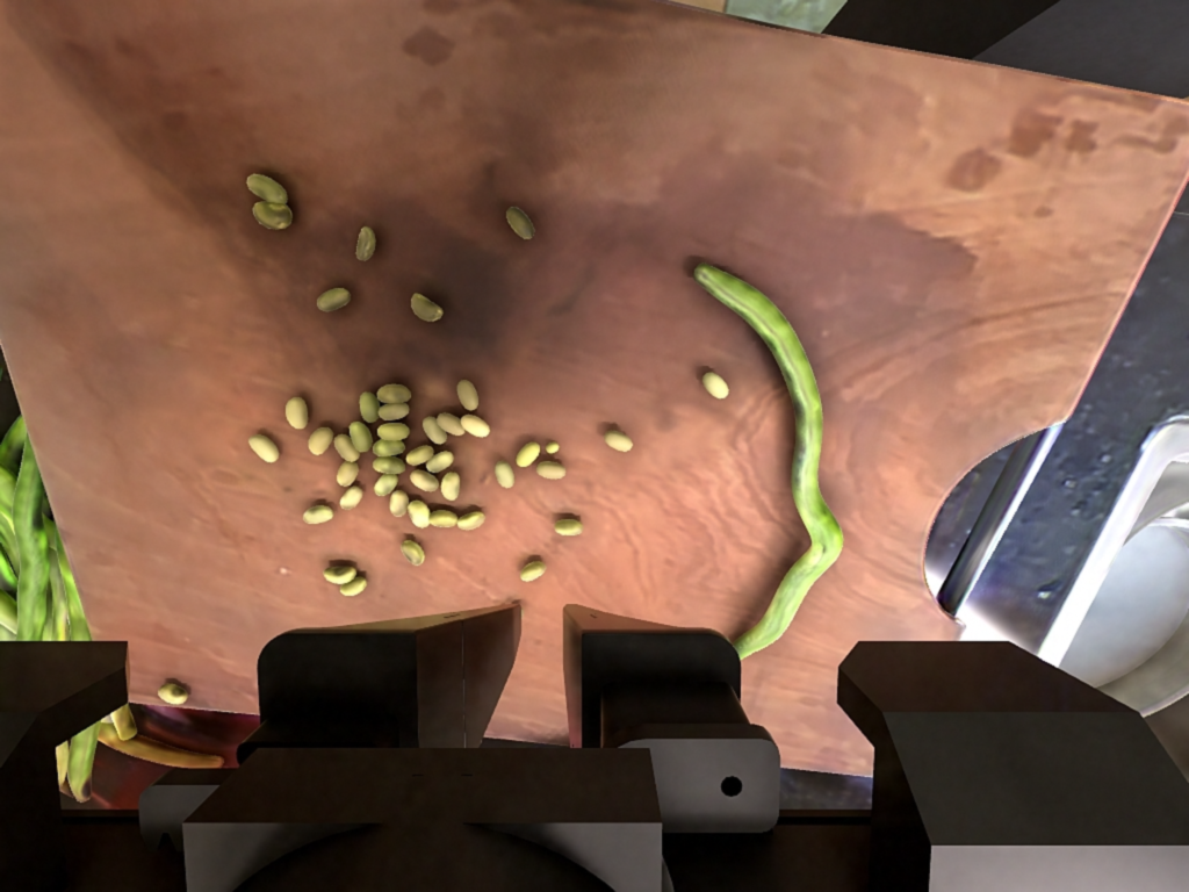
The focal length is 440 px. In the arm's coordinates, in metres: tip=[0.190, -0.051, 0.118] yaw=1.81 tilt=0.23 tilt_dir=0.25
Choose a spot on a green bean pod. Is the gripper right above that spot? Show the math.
Green bean pod: at (29, 544)
Spot straight below the gripper: (554, 550)
Offset right in the image ≈ -0.228 m
Offset up in the image ≈ 0.001 m
Image right, in the arm's axes = (cos(yaw), sin(yaw)) = (cos(1.81), sin(1.81)) = (-0.237, 0.972)
Image up, in the arm's axes = (-sin(yaw), cos(yaw)) = (-0.972, -0.237)
Move = offset right * image right + offset up * image up = -0.228 * (-0.237, 0.972) + 0.001 * (-0.972, -0.237) = (0.053, -0.222) m
New position = tip + move = (0.190, -0.051) + (0.053, -0.222) = (0.243, -0.273) m
Distance to move = sqrt(0.053^2 + (-0.222)^2) = 0.228 m
Lined up (within 0.02 m)? 0.228 >= 0.02, so no
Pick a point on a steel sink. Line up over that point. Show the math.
Steel sink: at (1162, 475)
Spot straight below the gripper: (554, 550)
Offset right in the image ≈ 0.300 m
Offset up in the image ≈ 0.020 m
Image right, in the arm's axes = (cos(yaw), sin(yaw)) = (cos(1.81), sin(1.81)) = (-0.237, 0.972)
Image up, in the arm's axes = (-sin(yaw), cos(yaw)) = (-0.972, -0.237)
Move = offset right * image right + offset up * image up = 0.300 * (-0.237, 0.972) + 0.020 * (-0.972, -0.237) = (-0.091, 0.287) m
New position = tip + move = (0.190, -0.051) + (-0.091, 0.287) = (0.099, 0.236) m
Distance to move = sqrt((-0.091)^2 + 0.287^2) = 0.301 m
Lined up before moving (within 0.02 m)? 0.301 >= 0.02, so no
